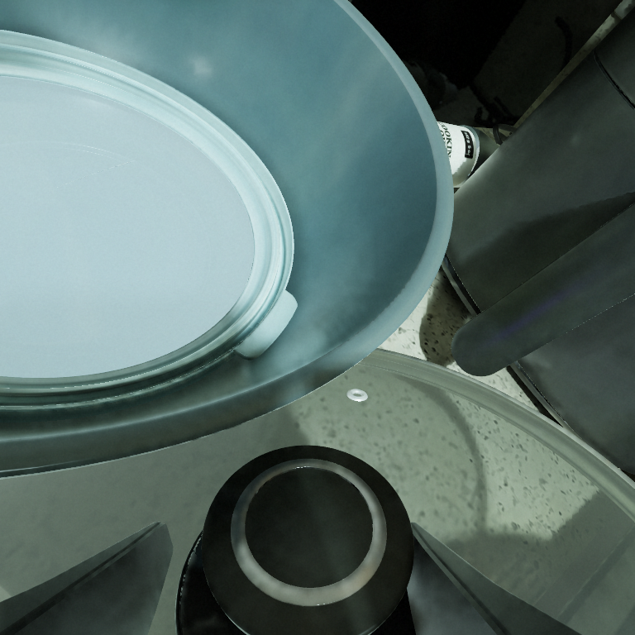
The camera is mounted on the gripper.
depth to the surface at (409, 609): 0.099m
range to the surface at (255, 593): 0.081m
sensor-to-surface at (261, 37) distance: 0.251m
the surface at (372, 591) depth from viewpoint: 0.083m
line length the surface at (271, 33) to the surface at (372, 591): 0.275m
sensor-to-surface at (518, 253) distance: 0.284m
